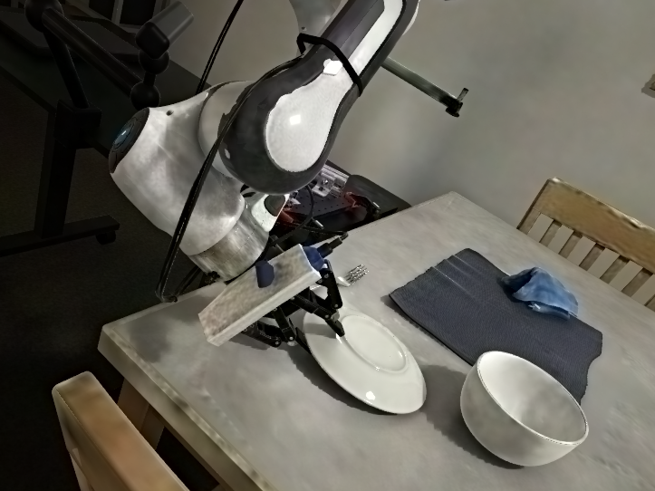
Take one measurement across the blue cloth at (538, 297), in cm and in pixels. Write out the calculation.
Real size ≈ 8.2 cm
Edges: (531, 309), (553, 277)
Size in the image = sqrt((553 - 531)^2 + (309 - 277)^2) = 39 px
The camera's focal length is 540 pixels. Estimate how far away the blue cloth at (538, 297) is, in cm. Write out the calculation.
Depth = focal length * real size / size in the image = 540 * 8.2 / 39 = 113.5 cm
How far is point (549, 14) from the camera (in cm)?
198.0
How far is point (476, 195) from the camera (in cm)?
230.6
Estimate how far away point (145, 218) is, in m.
2.31
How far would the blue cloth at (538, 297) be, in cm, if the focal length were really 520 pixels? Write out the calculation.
Depth = focal length * real size / size in the image = 520 * 8.2 / 39 = 109.3 cm
